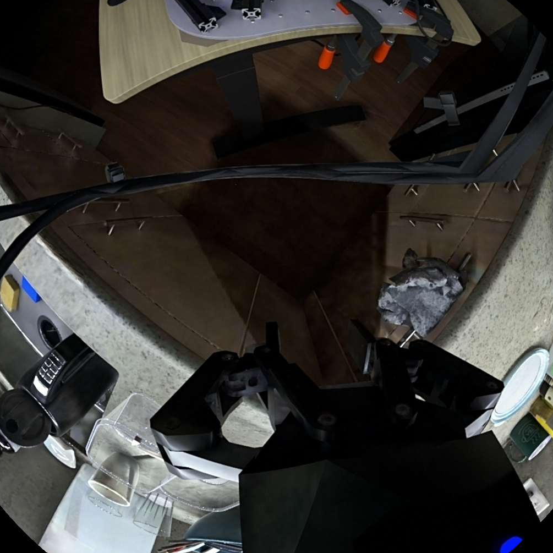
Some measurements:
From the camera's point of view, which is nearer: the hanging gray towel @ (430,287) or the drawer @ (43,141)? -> The hanging gray towel.
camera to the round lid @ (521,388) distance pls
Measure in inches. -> 12.1 in.
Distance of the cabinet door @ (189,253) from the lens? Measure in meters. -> 0.665 m.
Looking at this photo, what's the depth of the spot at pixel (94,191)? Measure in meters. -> 0.073 m.
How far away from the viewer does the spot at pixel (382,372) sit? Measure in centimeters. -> 8.7 cm.
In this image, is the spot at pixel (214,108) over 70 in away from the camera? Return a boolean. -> False
